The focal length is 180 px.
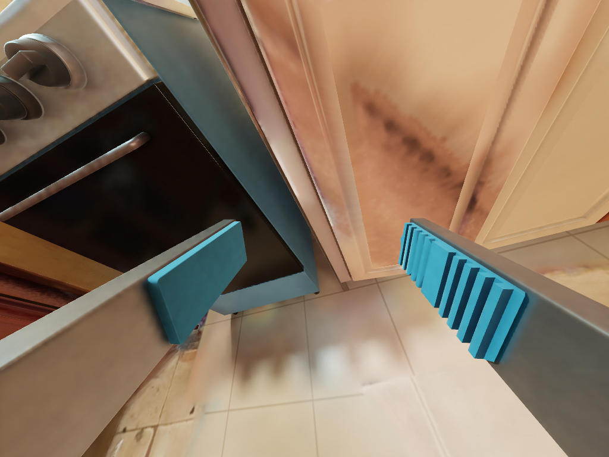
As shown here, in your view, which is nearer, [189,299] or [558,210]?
[189,299]

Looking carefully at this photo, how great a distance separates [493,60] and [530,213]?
46.3 centimetres

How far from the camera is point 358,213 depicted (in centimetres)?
41.7

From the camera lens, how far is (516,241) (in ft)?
1.809

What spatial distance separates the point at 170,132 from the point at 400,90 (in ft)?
1.197

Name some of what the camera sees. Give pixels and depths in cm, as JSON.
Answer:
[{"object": "stove knob", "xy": [44, 74], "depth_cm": 20.8}]

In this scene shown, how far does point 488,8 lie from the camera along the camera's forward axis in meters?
0.191

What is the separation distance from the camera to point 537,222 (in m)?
0.495

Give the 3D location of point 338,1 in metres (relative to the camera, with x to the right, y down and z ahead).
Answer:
(0.036, -0.242, 0.189)

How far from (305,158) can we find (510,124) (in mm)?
319

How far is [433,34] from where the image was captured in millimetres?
205

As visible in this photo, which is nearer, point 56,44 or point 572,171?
point 56,44

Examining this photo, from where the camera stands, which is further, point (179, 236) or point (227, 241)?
point (179, 236)

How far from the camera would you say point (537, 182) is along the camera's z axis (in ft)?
1.279

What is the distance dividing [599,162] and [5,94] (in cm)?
100.2

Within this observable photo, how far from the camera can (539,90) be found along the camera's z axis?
9.43 inches

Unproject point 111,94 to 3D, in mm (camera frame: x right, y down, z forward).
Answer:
(-280, -195, 257)

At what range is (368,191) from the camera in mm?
368
